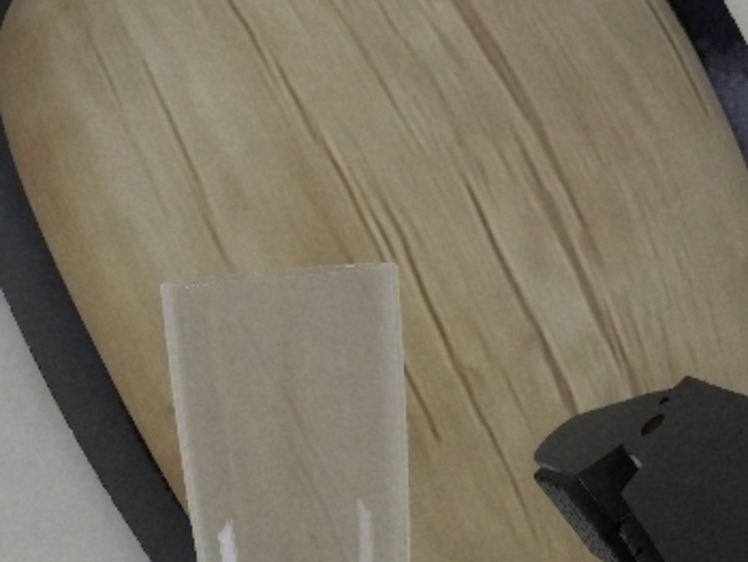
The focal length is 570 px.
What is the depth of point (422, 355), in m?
0.189
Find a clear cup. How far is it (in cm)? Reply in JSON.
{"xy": [278, 539], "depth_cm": 13.1}
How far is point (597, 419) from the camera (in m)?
0.083
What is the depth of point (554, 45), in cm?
17.5
